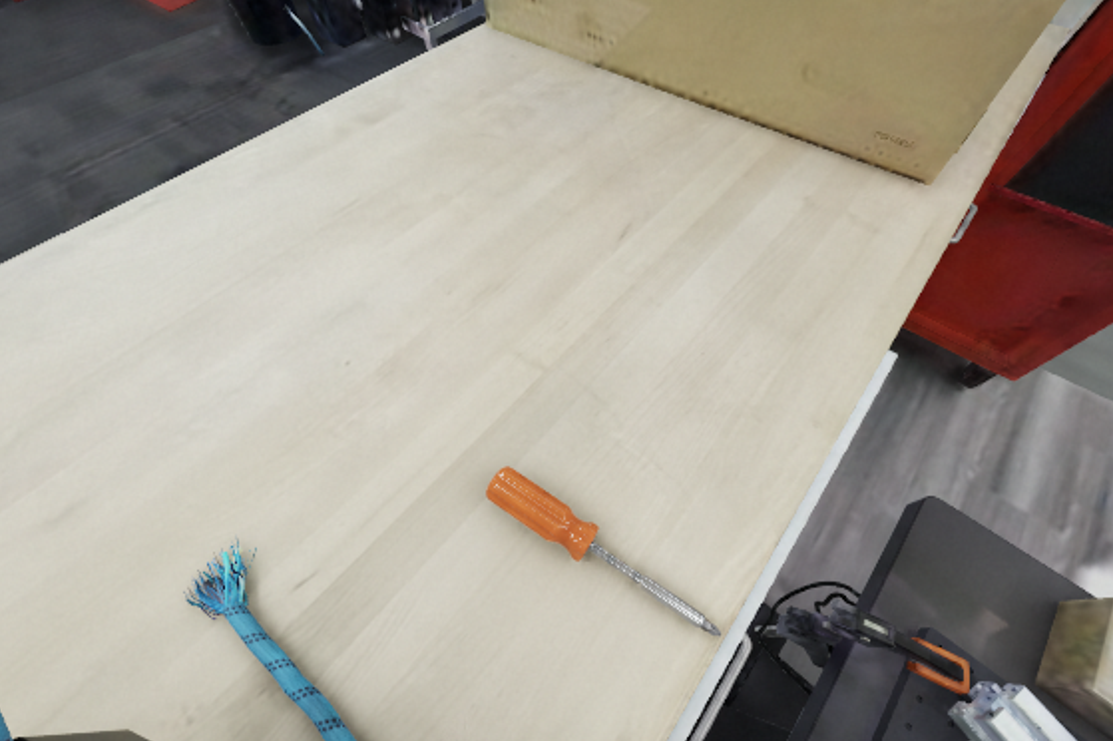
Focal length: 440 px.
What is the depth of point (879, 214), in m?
0.511
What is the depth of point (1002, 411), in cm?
131.5
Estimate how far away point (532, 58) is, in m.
0.727
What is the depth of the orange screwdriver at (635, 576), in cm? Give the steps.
Real span ≈ 18.7 cm
Opposite edges: (491, 480), (720, 632)
Span in the image = √((720 − 491)² + (632 − 480)²) = 275 px
Depth = focal length × real span ÷ span in the image = 440 × 18.7 ÷ 275 = 29.9 cm
